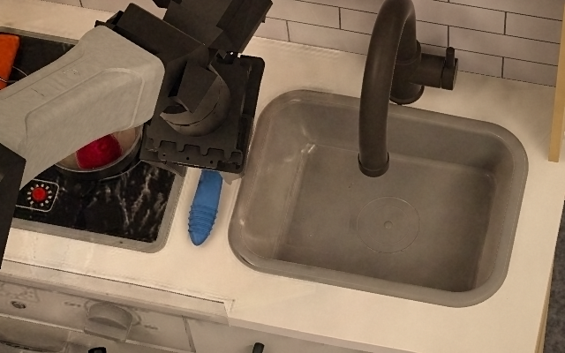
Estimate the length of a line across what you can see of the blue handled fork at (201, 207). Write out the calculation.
Physical size ≈ 2.3 cm
Edges: (190, 206), (216, 210)
Size in the image = √((216 - 190)² + (210 - 206)²) = 26 px
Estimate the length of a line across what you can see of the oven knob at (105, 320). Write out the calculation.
Physical size ≈ 4.0 cm
Edges: (86, 315), (130, 327)
Size in the image = √((130 - 86)² + (327 - 315)²) = 46 px
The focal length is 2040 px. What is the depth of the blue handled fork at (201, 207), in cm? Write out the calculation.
Distance = focal length · physical size / size in the image = 2040 · 2.3 / 26 = 180.5 cm
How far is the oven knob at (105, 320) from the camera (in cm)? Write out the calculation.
Distance = focal length · physical size / size in the image = 2040 · 4.0 / 46 = 177.4 cm
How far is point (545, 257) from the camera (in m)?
1.752
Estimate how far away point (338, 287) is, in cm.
175.1
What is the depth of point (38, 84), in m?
1.405
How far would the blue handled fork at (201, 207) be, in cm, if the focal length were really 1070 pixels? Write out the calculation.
Distance = focal length · physical size / size in the image = 1070 · 2.3 / 26 = 94.7 cm
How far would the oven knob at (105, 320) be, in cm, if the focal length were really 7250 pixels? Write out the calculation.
Distance = focal length · physical size / size in the image = 7250 · 4.0 / 46 = 630.4 cm
